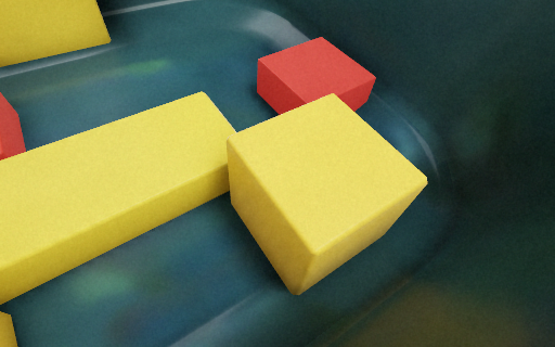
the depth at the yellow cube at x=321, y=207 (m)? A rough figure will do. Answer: 0.05 m.
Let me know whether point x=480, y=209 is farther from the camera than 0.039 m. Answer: Yep.
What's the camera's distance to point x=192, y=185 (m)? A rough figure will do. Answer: 0.07 m.
